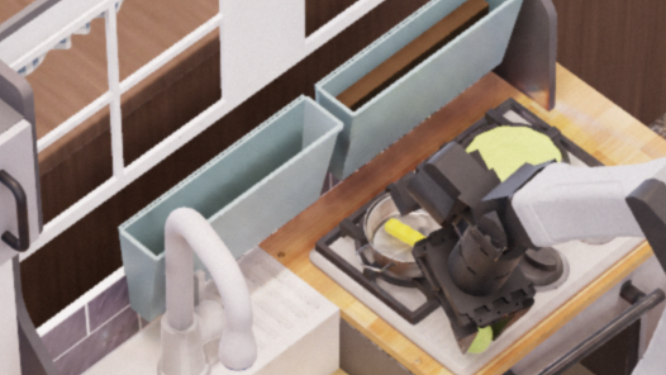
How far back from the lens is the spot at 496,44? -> 4.52 meters.
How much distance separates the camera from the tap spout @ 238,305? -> 4.14 meters.
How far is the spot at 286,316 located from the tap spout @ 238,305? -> 0.28 meters.
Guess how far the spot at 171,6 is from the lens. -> 4.48 meters.
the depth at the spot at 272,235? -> 4.48 meters.
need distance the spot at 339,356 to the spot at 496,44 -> 0.35 meters.
